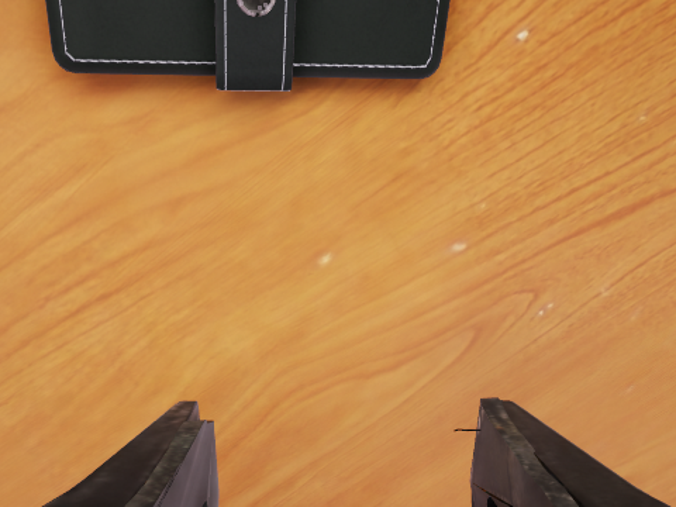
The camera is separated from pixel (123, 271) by 25 cm.
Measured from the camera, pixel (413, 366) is 29 cm away.
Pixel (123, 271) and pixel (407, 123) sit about 11 cm from each other.
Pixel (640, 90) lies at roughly 25 cm from the camera.
